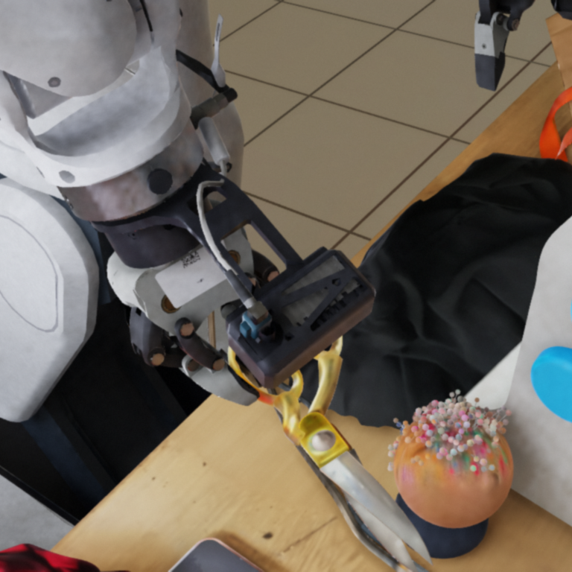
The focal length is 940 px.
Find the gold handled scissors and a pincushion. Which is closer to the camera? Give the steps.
Gold handled scissors: pixel (369, 491), depth ≈ 50.9 cm
Pincushion: pixel (442, 445), depth ≈ 61.0 cm
Depths: 50.9 < 61.0
Answer: gold handled scissors
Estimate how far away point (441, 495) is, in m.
0.606
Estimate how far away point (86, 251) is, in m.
0.874
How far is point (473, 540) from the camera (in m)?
0.658
